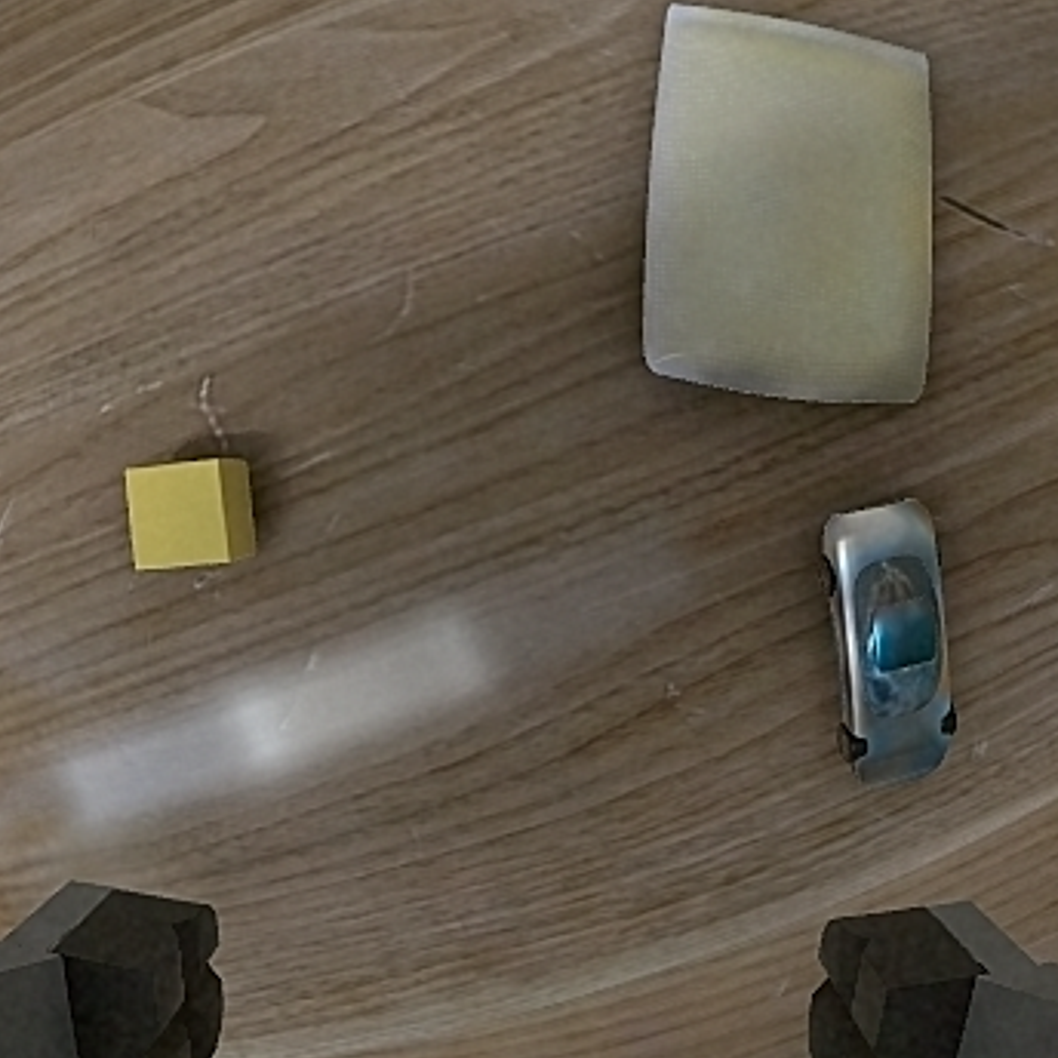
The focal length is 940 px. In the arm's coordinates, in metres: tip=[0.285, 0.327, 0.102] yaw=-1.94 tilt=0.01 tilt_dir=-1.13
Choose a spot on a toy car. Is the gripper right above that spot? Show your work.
Toy car: pixel (884, 659)
Where the gripper would land: (515, 669)
Error right in the image ≈ 0.093 m
Error up in the image ≈ 0.005 m
Image right, in the arm's axes = (cos(yaw), sin(yaw)) = (cos(-1.94), sin(-1.94)) = (-0.361, -0.933)
Image up, in the arm's axes = (-sin(yaw), cos(yaw)) = (0.933, -0.361)
Move = error right × image right + error up × image up = 0.093 × (-0.361, -0.933) + 0.005 × (0.933, -0.361) = (-0.029, -0.089) m
Target = tip + move = (0.285, 0.327) + (-0.029, -0.089) = (0.256, 0.238) m
Length of the move = √((-0.029)² + (-0.089)²) = 0.094 m
Lined up (within 0.02 m)? 0.094 ≥ 0.02, so no
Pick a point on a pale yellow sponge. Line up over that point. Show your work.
Pale yellow sponge: pixel (828, 232)
Where the gripper would land: (515, 669)
Error right in the image ≈ 0.077 m
Error up in the image ≈ 0.111 m
Image right, in the arm's axes = (cos(yaw), sin(yaw)) = (cos(-1.94), sin(-1.94)) = (-0.361, -0.933)
Image up, in the arm's axes = (-sin(yaw), cos(yaw)) = (0.933, -0.361)
Move = error right × image right + error up × image up = 0.077 × (-0.361, -0.933) + 0.111 × (0.933, -0.361) = (0.076, -0.112) m
Target = tip + move = (0.285, 0.327) + (0.076, -0.112) = (0.361, 0.215) m
Length of the move = √(0.076² + (-0.112)²) = 0.135 m
Lined up before moving (within 0.02 m)? 0.135 ≥ 0.02, so no
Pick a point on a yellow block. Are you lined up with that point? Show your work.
Yellow block: pixel (182, 530)
Where the gripper would land: (515, 669)
Error right in the image ≈ -0.079 m
Error up in the image ≈ 0.034 m
Image right, in the arm's axes = (cos(yaw), sin(yaw)) = (cos(-1.94), sin(-1.94)) = (-0.361, -0.933)
Image up, in the arm's axes = (-sin(yaw), cos(yaw)) = (0.933, -0.361)
Move = error right × image right + error up × image up = -0.079 × (-0.361, -0.933) + 0.034 × (0.933, -0.361) = (0.060, 0.061) m
Target = tip + move = (0.285, 0.327) + (0.060, 0.061) = (0.345, 0.388) m
Length of the move = √(0.060² + 0.061²) = 0.086 m
Lined up (within 0.02 m)? 0.086 ≥ 0.02, so no
